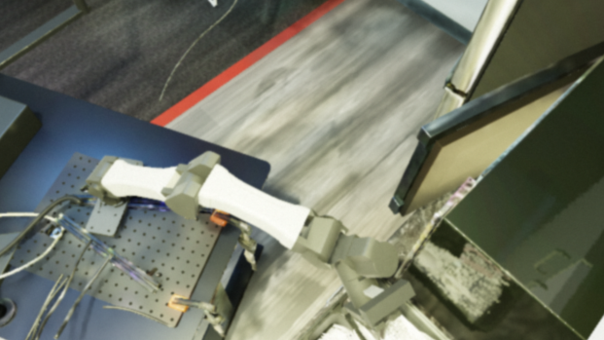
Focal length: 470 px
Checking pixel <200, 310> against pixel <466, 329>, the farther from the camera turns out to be pixel <200, 310>.
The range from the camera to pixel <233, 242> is 1.10 m.
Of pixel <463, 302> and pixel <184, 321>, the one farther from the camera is pixel <184, 321>.
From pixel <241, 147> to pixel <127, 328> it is 1.18 m.
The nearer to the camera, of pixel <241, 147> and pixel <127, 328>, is pixel <127, 328>.
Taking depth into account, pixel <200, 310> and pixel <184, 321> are 0.04 m apart.
